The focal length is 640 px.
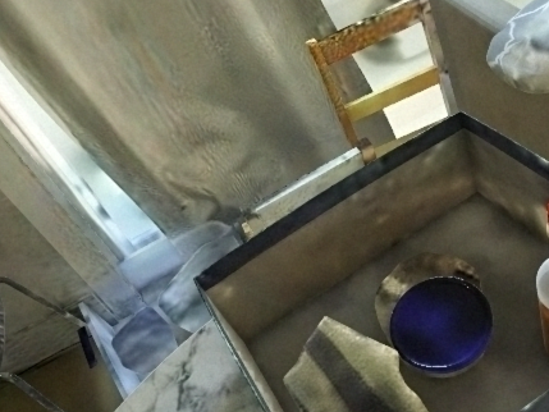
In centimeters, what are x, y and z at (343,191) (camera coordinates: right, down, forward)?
(6.7, -1.4, 62.1)

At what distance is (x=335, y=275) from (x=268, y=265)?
0.09 meters

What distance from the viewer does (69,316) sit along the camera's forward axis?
170.9cm

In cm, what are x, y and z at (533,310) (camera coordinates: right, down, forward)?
(23.6, 9.5, 57.3)

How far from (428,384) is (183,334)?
1243mm

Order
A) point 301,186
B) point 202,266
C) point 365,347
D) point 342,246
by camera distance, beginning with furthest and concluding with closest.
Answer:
point 202,266, point 301,186, point 342,246, point 365,347

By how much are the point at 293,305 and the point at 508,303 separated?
8.49 inches

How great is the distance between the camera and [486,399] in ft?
1.75

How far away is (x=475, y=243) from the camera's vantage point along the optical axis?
649mm

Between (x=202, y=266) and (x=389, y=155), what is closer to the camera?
(x=389, y=155)

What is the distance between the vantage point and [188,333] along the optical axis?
1.73 m

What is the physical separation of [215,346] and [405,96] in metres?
0.95

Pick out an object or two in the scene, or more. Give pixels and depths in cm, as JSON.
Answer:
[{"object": "blue lid", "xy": [454, 328], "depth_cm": 51.7}]

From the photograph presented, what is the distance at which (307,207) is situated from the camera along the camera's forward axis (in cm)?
61.4

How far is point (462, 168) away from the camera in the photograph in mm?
668

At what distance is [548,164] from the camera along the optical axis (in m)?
0.54

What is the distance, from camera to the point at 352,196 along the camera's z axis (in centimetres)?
62.9

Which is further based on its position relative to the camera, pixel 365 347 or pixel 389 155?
pixel 389 155
